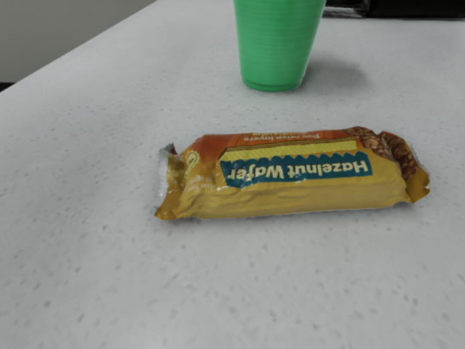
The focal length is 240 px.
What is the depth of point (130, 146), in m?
0.15
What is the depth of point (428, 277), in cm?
9.4
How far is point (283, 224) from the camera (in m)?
0.11
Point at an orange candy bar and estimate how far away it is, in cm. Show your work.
Location: (343, 174)
Edges: (161, 179), (423, 165)
Size in pixels = √((423 - 161)² + (179 - 165)²) = 262 px
Real size ≈ 11.9 cm
Distance from the camera = focal length × real size / size in pixels = 240 × 11.9 / 262 = 10.9 cm
